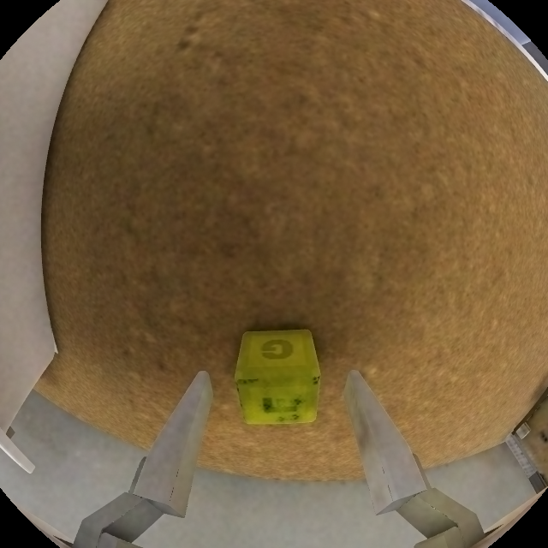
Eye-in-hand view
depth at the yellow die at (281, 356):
10.3 centimeters
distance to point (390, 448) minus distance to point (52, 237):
-4.6 centimeters
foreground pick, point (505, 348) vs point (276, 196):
point (276, 196)
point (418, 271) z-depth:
11.4 centimeters
